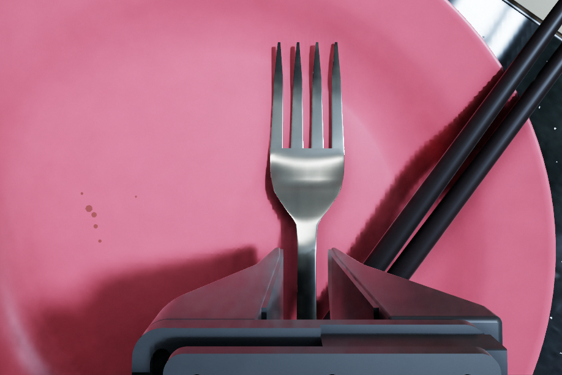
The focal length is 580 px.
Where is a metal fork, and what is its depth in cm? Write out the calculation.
Position in the image: (312, 175)
Edges: (271, 181), (342, 181)
Span in pixels = 342 - 271 = 71 px
Physical span ≈ 2.4 cm
Depth = focal length * physical span / span in pixels = 580 * 2.4 / 71 = 19.6 cm
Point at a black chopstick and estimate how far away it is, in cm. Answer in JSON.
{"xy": [393, 234], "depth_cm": 18.7}
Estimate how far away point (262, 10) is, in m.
0.198
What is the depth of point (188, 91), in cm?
20.5
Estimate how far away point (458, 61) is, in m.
0.187
